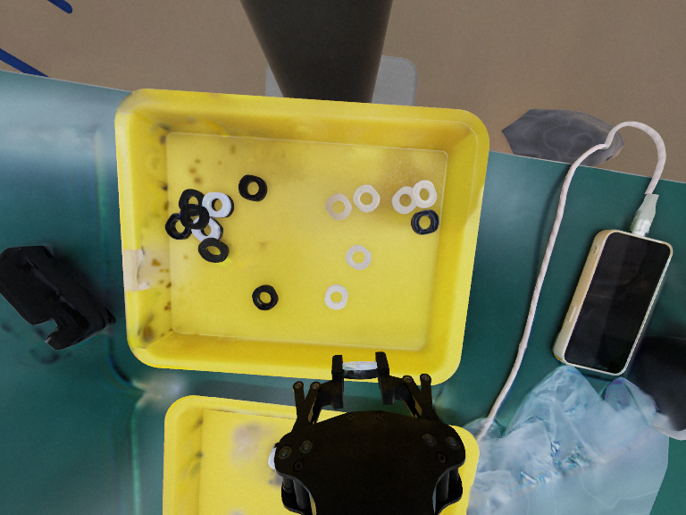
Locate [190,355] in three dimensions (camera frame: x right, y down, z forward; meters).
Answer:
(-0.155, 0.100, 0.216)

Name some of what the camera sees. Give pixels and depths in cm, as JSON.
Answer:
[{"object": "yellow tray", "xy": [279, 231], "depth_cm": 22.4}, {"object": "phone", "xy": [595, 316], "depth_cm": 22.4}, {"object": "black ring", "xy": [263, 289], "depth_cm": 22.2}, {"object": "pale pink cable", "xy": [561, 208], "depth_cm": 21.1}]

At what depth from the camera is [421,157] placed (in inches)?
8.45

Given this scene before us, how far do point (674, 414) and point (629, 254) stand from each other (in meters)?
0.163

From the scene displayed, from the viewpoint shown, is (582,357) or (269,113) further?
(582,357)

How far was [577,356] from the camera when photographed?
228 mm

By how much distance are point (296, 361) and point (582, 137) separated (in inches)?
47.56

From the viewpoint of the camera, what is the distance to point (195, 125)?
204mm

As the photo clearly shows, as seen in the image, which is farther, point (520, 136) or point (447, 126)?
point (520, 136)

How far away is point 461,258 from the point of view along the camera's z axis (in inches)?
7.84

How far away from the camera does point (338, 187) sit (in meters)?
0.219

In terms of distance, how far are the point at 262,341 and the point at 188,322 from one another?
0.087 metres

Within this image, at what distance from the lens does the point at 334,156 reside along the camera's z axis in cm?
21.5

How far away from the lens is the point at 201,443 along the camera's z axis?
0.253 m

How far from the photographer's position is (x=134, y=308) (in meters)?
0.206

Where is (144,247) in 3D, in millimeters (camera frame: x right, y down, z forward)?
(-194, -10, 207)

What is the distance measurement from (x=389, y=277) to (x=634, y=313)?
0.852 ft

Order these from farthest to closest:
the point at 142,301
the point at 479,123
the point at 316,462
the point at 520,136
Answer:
1. the point at 520,136
2. the point at 142,301
3. the point at 479,123
4. the point at 316,462
